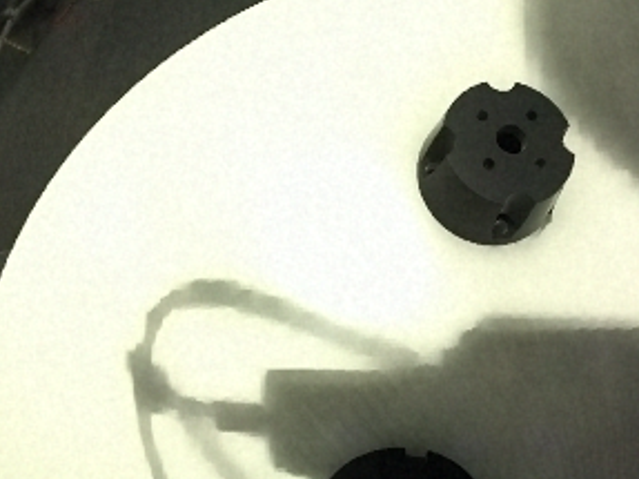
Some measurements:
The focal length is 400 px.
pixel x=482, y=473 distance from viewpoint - 5.4 inches.
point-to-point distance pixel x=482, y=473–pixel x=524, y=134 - 5.3 inches.
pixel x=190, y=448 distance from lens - 6.5 inches.
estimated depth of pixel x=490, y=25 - 6.7 inches.
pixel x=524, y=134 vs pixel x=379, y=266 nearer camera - Pixel x=524, y=134.
